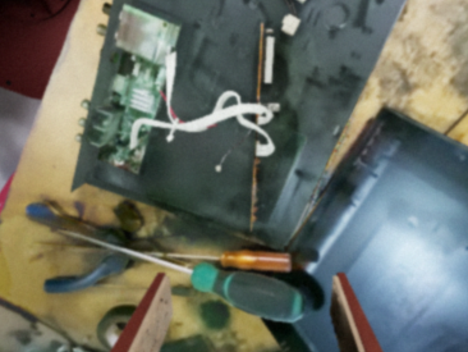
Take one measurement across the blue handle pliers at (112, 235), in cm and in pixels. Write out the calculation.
Actual size ≈ 14.2 cm
Opposite edges: (27, 205), (159, 252)
Size in the image = √((159 − 27)² + (252 − 205)²) = 140 px
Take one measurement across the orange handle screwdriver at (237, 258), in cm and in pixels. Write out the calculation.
Actual size ≈ 16.2 cm
Opposite edges: (139, 252), (291, 262)
Size in the image = √((291 − 139)² + (262 − 252)²) = 152 px
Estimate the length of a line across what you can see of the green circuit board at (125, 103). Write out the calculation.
Actual size ≈ 14.9 cm
Opposite edges: (108, 163), (154, 9)
Size in the image = √((154 − 108)² + (163 − 9)²) = 161 px
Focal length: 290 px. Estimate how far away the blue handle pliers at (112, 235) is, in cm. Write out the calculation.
Distance from the camera = focal length × actual size / size in the image = 290 × 14.2 / 140 = 29.4 cm
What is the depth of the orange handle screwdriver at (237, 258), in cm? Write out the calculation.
Distance from the camera = focal length × actual size / size in the image = 290 × 16.2 / 152 = 30.9 cm
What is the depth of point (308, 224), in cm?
30.3
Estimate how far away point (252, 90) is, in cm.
26.9
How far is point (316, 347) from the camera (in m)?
0.315
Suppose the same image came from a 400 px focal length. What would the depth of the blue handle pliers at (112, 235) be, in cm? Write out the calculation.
Distance from the camera = focal length × actual size / size in the image = 400 × 14.2 / 140 = 40.6 cm
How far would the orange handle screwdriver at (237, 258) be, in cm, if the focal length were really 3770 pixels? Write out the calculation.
Distance from the camera = focal length × actual size / size in the image = 3770 × 16.2 / 152 = 401.8 cm
